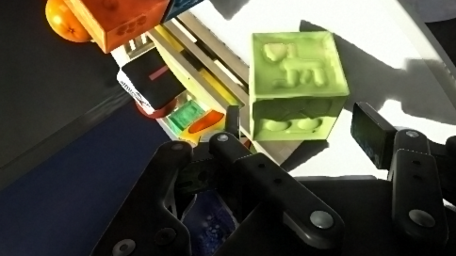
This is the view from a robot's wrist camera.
lateral correction for point 154,36 = Left
end effector to point 154,36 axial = 13.5 cm
